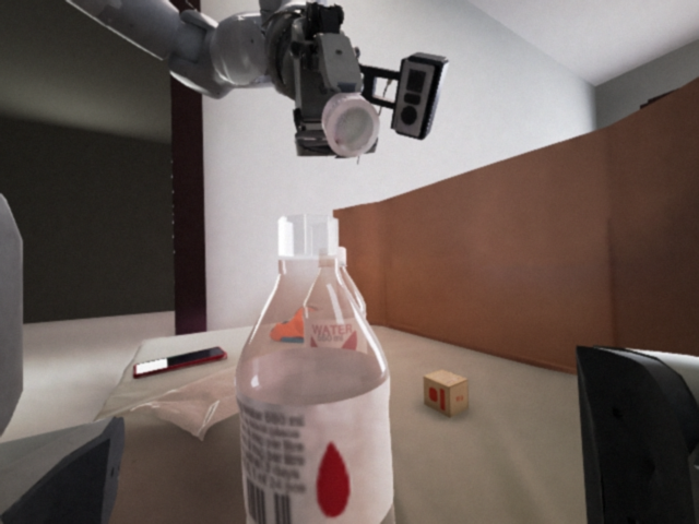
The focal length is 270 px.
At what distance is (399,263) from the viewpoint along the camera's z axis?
33.06 inches

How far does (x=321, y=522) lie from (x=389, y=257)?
803 mm

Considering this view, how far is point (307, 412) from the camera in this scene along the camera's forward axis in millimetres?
92

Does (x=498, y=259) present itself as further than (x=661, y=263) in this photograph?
Yes

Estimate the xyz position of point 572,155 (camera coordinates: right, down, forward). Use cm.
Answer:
(39.0, -18.6, 47.6)

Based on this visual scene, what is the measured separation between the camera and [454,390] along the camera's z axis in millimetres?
370

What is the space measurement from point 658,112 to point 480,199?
282 mm

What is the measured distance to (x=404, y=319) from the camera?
0.825m

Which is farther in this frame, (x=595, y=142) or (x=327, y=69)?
(x=595, y=142)

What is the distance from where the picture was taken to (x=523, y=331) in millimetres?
547

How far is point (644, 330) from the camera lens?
397mm

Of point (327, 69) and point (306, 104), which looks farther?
point (306, 104)

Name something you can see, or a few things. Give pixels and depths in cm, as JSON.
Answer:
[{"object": "phone", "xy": [218, 353], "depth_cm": 62.8}, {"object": "small tan cube box", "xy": [442, 396], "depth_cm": 37.1}, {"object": "off-white textured sheet", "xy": [188, 407], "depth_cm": 39.7}, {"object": "clear water bottle", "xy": [339, 440], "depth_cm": 9.5}]

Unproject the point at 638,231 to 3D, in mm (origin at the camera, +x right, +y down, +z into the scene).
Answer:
(424, -44, 400)

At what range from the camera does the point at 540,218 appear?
1.702ft

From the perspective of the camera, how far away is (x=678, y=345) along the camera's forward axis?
358 millimetres

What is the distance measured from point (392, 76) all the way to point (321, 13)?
116 mm

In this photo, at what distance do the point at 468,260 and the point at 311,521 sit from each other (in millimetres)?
631
